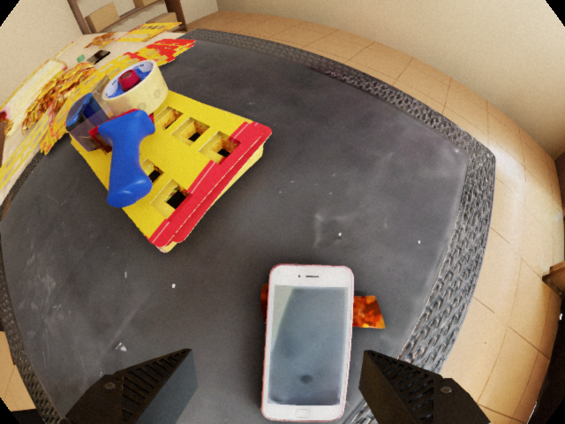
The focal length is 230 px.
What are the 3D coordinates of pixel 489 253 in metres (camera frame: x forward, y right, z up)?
(0.912, 1.145, -0.227)

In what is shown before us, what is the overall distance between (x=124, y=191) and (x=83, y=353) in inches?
7.92

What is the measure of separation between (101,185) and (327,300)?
0.32m

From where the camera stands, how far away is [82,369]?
5.97 inches

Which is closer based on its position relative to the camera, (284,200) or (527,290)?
(284,200)

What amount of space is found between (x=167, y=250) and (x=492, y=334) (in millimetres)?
1417

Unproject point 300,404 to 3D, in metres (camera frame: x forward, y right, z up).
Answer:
(0.143, 0.015, -0.155)

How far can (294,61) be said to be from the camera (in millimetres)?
366

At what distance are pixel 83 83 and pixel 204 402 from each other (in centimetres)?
72.1

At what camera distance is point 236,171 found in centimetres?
22.8

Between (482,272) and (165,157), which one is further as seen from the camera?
(482,272)

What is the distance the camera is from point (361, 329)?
0.18m

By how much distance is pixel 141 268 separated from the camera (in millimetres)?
209

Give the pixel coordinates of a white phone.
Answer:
(312, 301)

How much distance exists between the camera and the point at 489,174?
254 mm

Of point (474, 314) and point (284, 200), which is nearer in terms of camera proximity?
point (284, 200)

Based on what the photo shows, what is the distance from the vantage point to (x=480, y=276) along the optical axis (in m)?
0.86

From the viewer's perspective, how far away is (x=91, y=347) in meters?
0.17

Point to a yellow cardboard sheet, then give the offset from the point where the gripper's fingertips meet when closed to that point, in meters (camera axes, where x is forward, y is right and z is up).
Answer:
(161, 150), offset (0.119, -0.138, 0.160)
